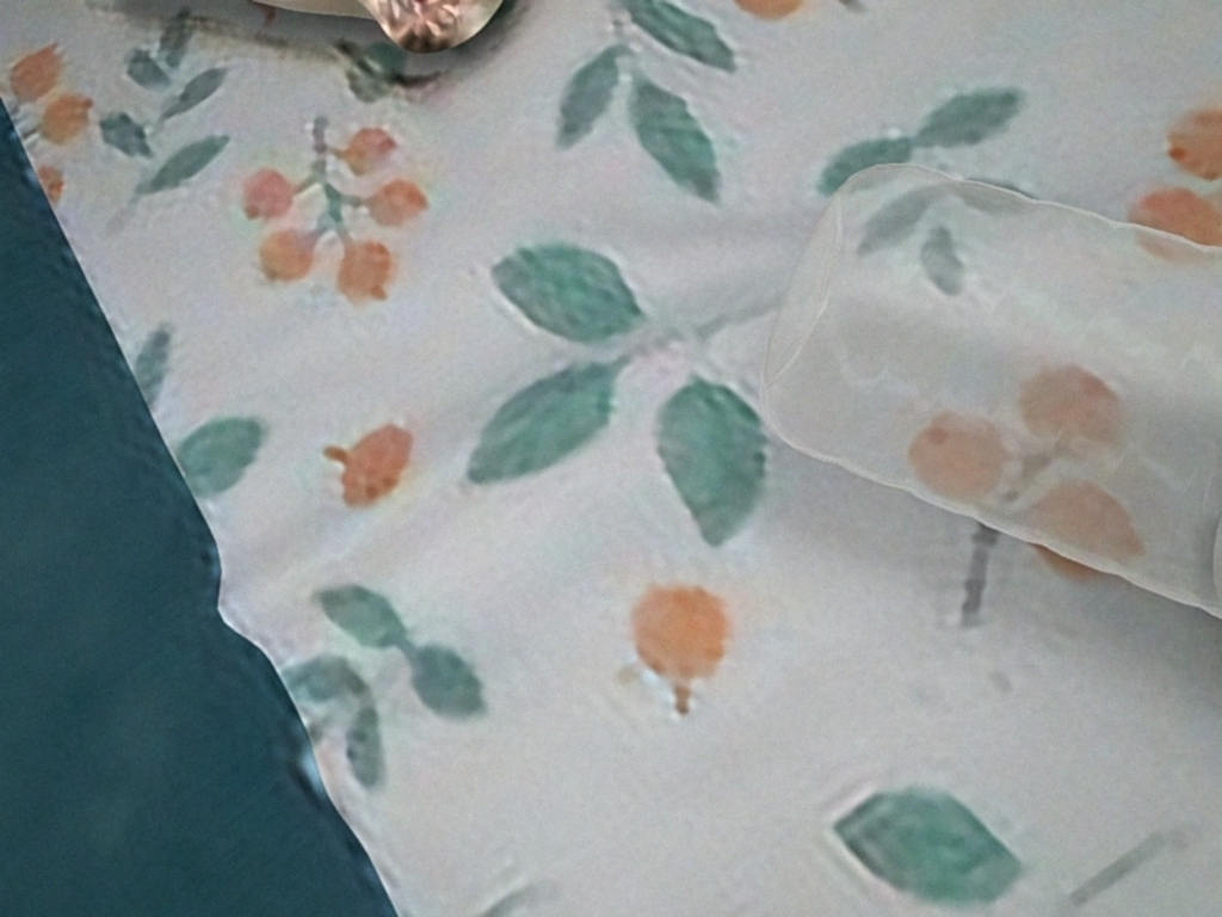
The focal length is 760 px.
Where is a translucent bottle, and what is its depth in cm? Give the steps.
Pixel: (942, 348)
Edges: (977, 520), (1096, 213)
Apparent span = √((1096 - 977)² + (520 - 213)²) = 329 px
Physical span ≈ 5.7 cm
Depth = focal length × physical span / apparent span = 760 × 5.7 / 329 = 13.2 cm
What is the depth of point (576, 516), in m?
0.197
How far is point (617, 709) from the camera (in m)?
0.183
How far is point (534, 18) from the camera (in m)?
0.243
